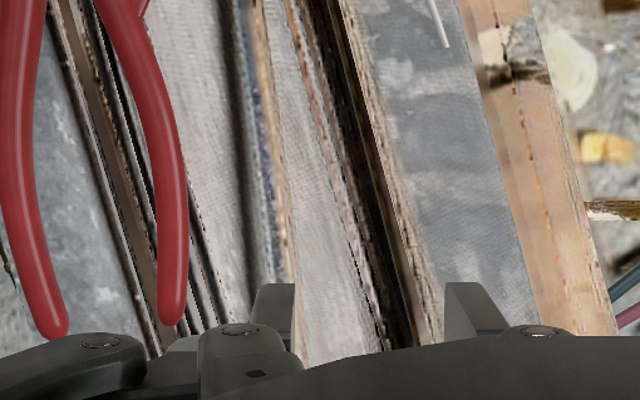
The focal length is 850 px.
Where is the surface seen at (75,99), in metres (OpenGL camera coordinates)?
(-0.086, 0.035, -0.299)

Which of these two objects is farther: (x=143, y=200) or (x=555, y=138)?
(x=555, y=138)

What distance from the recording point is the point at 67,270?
0.993ft

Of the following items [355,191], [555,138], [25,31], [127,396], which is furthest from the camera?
[555,138]

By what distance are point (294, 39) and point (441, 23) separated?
0.170ft

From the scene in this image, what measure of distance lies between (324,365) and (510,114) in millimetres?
354

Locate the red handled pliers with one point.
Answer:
(13, 115)

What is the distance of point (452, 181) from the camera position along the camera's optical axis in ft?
1.00

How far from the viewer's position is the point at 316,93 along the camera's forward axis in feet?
0.98

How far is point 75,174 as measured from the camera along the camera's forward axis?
0.30 m

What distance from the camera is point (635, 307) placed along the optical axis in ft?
2.83

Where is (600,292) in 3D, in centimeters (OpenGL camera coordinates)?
(12.5, -4.1, -37.6)

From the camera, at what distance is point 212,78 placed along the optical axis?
292 millimetres

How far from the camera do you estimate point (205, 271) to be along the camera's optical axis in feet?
0.98

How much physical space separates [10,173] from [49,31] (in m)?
0.05

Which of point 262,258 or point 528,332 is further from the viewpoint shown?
point 262,258

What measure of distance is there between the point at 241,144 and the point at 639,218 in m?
0.19

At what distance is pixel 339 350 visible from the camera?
29.7 centimetres
